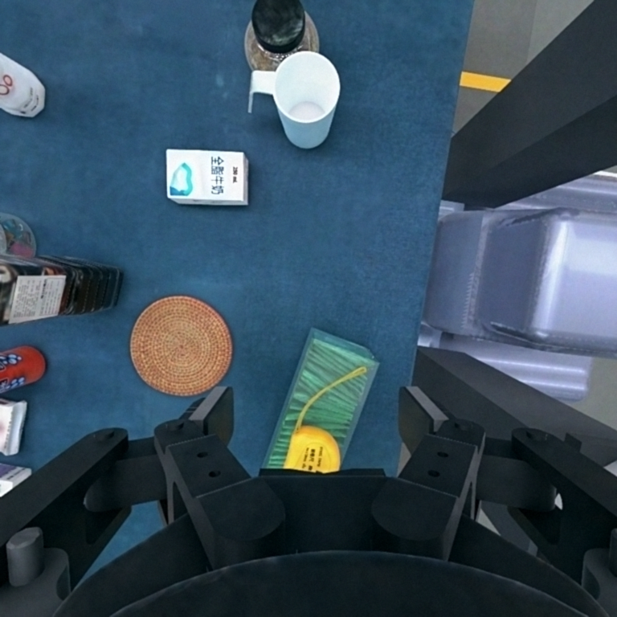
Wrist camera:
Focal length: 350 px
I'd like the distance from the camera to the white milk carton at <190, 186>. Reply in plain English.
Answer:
Roughly 0.474 m.
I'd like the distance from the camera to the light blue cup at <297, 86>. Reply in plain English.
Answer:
Roughly 0.459 m.
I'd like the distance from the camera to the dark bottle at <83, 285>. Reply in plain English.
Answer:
Roughly 0.436 m.
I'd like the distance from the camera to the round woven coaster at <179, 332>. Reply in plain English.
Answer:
Roughly 0.532 m.
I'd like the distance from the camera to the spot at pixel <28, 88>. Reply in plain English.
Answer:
Roughly 0.473 m.
